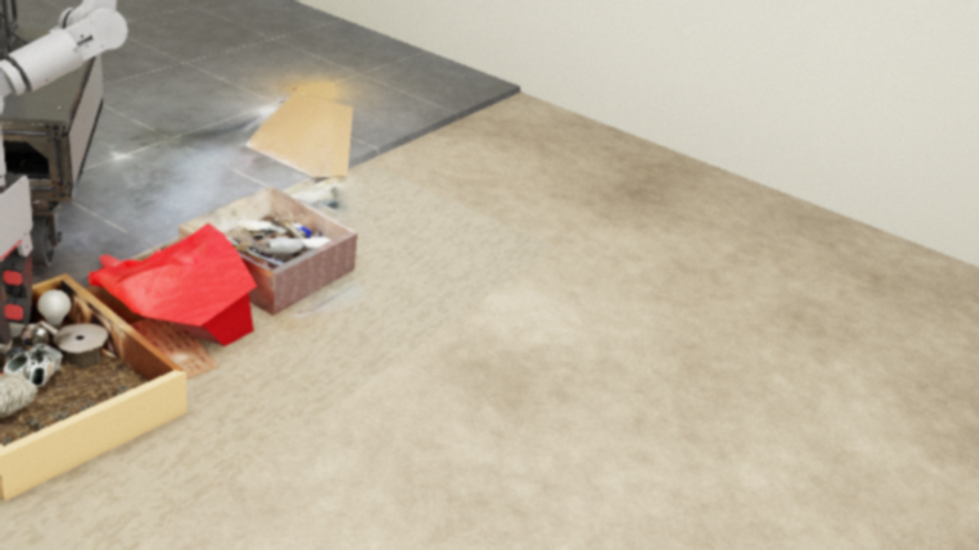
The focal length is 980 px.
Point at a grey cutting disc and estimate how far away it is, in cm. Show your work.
Pixel: (66, 336)
Opposite edges: (53, 337), (108, 337)
Size in pixels = 108 − 53 = 55 px
Physical size ≈ 10.4 cm
Depth = focal length × physical size ÷ size in pixels = 980 × 10.4 ÷ 55 = 185.3 cm
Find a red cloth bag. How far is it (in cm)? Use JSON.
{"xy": [208, 310], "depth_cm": 201.1}
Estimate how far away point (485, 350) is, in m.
2.227
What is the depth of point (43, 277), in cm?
217.9
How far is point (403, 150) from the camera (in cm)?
305.0
